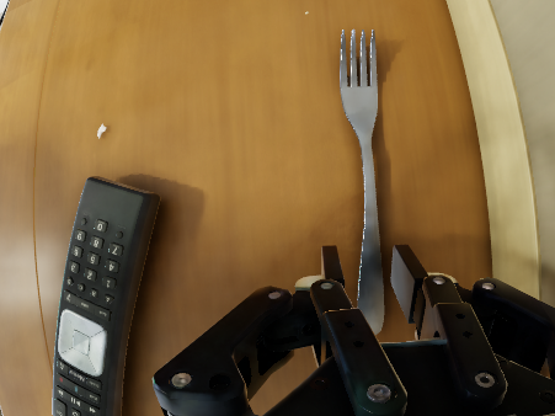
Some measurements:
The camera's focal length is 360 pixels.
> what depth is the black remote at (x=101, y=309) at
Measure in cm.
17.7 cm
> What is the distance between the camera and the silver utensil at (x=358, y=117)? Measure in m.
0.193 m
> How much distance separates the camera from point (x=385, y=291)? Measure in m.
0.188 m
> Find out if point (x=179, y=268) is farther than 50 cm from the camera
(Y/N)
N
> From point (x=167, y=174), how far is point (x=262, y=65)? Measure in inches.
3.4 in
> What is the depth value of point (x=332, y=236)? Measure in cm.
19.3 cm
